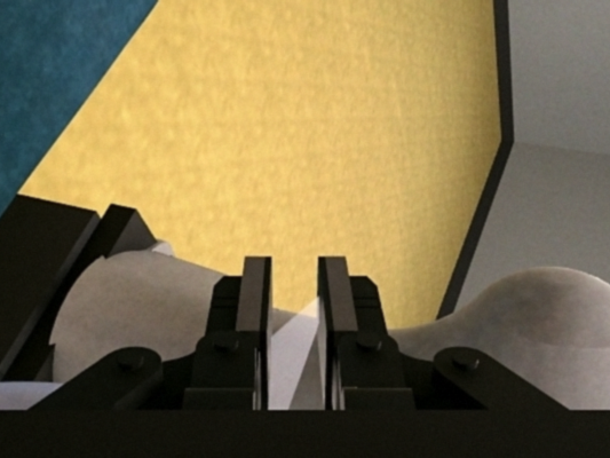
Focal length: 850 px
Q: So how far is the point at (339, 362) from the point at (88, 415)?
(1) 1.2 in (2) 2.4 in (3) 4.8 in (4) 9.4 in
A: (3)
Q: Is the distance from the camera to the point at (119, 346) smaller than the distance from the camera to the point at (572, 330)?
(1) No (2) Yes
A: (1)
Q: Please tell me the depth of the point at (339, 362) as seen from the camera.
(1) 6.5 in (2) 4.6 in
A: (1)
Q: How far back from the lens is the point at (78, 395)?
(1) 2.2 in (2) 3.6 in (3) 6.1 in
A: (3)
